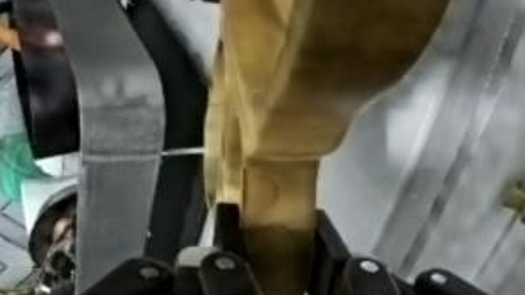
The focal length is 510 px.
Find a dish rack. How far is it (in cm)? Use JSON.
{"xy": [102, 63], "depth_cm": 37.2}
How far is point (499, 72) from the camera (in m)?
0.246
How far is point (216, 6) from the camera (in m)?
0.416
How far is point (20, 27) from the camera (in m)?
0.399
